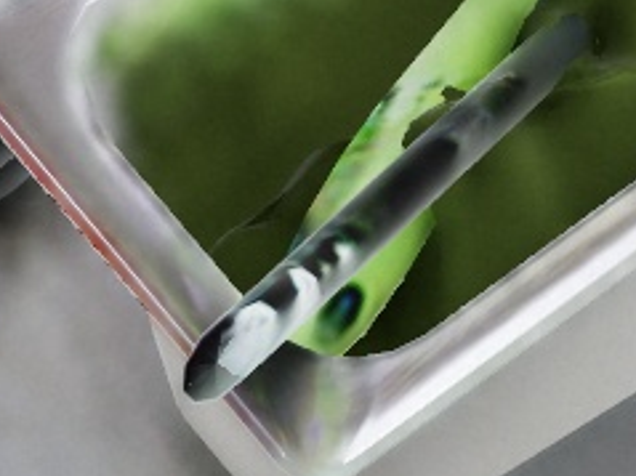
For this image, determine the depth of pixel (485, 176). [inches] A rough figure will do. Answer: 43 inches
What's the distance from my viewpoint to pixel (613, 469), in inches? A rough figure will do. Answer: 42 inches
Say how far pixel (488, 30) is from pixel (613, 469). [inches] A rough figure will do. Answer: 4 inches
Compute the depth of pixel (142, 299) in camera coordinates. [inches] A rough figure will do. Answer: 41 inches
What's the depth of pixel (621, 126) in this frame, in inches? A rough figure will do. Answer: 44 inches
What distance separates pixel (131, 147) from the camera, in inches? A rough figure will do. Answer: 43 inches
